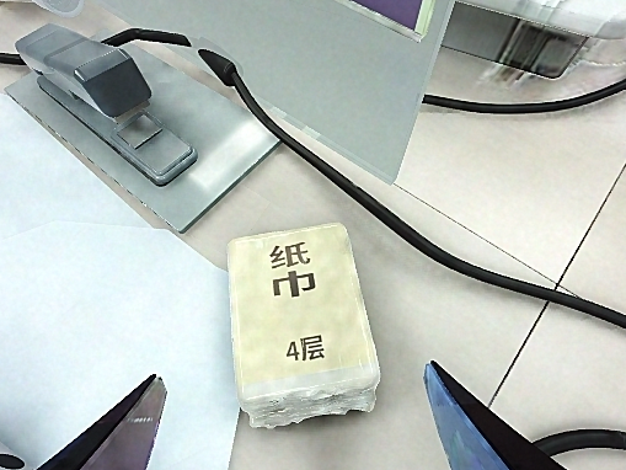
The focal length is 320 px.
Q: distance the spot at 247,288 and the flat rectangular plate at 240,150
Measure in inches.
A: 4.1 in.
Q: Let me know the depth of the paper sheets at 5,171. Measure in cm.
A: 20.8 cm.
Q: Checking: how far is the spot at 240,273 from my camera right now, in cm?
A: 14.0 cm.
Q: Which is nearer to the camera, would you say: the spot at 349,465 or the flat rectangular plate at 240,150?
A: The spot at 349,465.
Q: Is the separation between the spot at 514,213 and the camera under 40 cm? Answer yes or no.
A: Yes.
